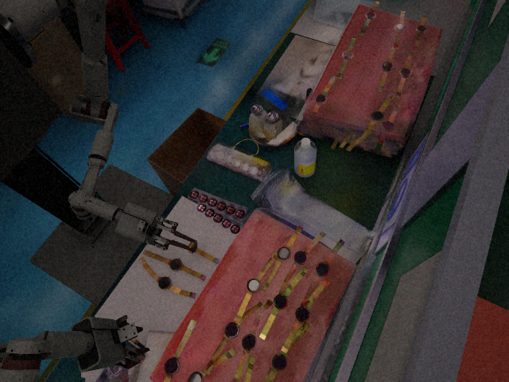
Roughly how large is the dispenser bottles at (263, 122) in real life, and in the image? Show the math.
Physical size ≈ 12.7 cm
Edges: (249, 117), (281, 130)
Apparent size = sqrt((281 - 249)^2 + (130 - 117)^2) = 35 px
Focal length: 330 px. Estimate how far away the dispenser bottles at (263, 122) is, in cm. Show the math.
Depth = focal length * physical size / apparent size = 330 * 12.7 / 35 = 119.7 cm
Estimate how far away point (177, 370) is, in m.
0.813
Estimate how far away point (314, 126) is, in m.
1.115
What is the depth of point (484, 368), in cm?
78.7
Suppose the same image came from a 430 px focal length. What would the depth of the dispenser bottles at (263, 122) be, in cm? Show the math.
Depth = focal length * physical size / apparent size = 430 * 12.7 / 35 = 156.0 cm
